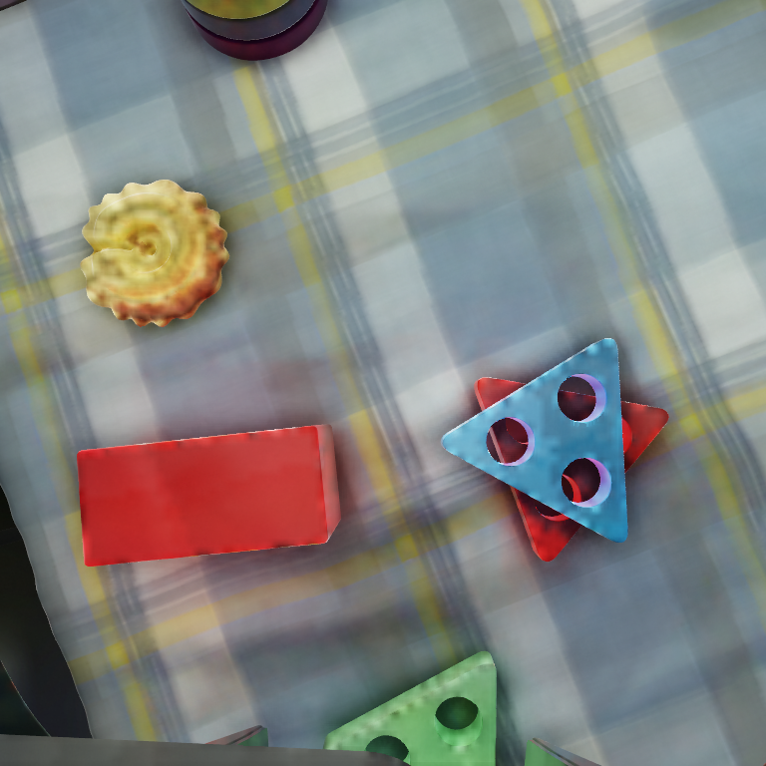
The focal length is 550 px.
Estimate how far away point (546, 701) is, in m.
0.152
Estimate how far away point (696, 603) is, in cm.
15.2
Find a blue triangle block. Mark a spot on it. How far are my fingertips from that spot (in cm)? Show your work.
Where the fingertips would meet: at (395, 748), depth ≈ 13.8 cm
Blue triangle block: at (544, 411), depth ≈ 14.1 cm
Ahead = object depth - fingertip depth = 14.1 - 13.8 = 0.3 cm
Right of the fingertips ≈ 3.8 cm
Down from the fingertips ≈ -8.5 cm
Straight-line distance = √(ahead² + right² + down²) = √(0.3² + 3.8² + (-8.5)²) = 9.3 cm
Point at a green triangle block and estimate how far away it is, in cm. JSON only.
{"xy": [394, 718], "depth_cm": 14.6}
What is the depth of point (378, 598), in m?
0.155
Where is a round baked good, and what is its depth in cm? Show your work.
Position in the image: (159, 230)
Edges: (81, 260), (225, 247)
Apparent size = √((225 - 81)² + (260 - 247)²) = 145 px
Actual size ≈ 4.2 cm
Depth = focal length × actual size / apparent size = 550 × 4.2 / 145 = 15.9 cm
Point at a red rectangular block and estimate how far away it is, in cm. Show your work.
Position in the image: (137, 497)
Edges: (79, 508), (338, 482)
Apparent size = √((338 - 79)² + (508 - 482)²) = 260 px
Actual size ≈ 6.3 cm
Depth = focal length × actual size / apparent size = 550 × 6.3 / 260 = 13.3 cm
